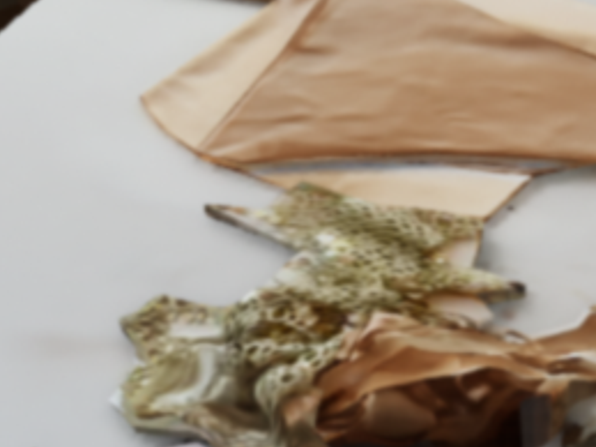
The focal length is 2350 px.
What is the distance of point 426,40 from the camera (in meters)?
1.176

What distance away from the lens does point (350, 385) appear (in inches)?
36.33

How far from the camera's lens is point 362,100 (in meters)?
1.131

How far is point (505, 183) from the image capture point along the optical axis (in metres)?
1.078

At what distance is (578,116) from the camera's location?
1114 mm

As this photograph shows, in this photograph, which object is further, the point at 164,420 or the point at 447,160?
the point at 447,160

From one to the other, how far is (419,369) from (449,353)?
0.015 meters

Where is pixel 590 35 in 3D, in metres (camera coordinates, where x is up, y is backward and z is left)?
(0.093, -1.184, -0.145)

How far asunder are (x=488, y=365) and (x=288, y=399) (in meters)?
0.078

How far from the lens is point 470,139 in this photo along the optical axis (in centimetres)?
109.9

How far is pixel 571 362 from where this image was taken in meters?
0.945

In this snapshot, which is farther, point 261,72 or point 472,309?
point 261,72

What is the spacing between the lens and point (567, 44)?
1.177 meters

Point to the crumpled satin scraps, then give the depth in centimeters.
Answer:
(486, 392), 91.0 centimeters

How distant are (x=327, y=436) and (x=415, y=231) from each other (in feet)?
0.520

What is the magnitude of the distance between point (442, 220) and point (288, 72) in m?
0.146

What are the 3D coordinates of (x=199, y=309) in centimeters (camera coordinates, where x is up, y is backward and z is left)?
(-3.6, -99.1, 4.2)
